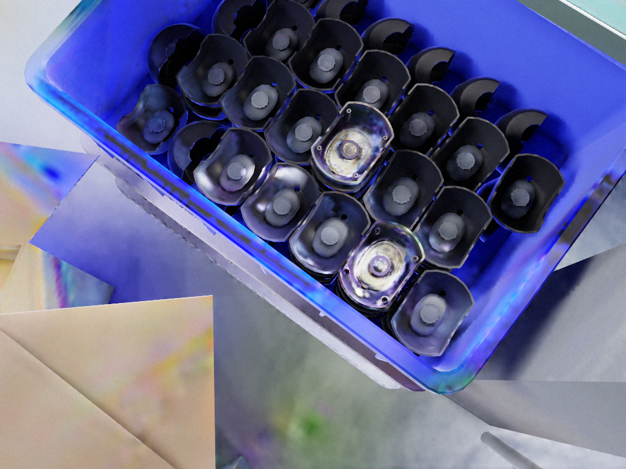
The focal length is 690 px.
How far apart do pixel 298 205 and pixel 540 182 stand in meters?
0.26

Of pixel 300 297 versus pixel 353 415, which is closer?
pixel 300 297

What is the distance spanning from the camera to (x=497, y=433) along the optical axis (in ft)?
3.72

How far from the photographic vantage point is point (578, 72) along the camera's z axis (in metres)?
0.71

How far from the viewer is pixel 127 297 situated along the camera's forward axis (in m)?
1.16

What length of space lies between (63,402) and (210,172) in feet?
0.91

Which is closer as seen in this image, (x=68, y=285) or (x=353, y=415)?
(x=68, y=285)

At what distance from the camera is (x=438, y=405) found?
114.1cm

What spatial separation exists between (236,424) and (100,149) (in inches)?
20.47

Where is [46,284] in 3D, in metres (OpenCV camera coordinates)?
(-0.335, 0.063, 0.863)

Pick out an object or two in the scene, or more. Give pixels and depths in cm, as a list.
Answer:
- dark grey half shell (414,323): 69.1 cm

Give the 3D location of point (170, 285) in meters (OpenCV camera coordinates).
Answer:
(-0.241, 0.087, 1.164)

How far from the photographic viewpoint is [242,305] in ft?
3.81

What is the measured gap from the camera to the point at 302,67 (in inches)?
30.21

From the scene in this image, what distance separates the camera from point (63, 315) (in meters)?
0.63

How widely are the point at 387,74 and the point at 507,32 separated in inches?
5.23

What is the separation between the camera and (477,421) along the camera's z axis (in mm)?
1138

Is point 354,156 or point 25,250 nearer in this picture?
point 354,156
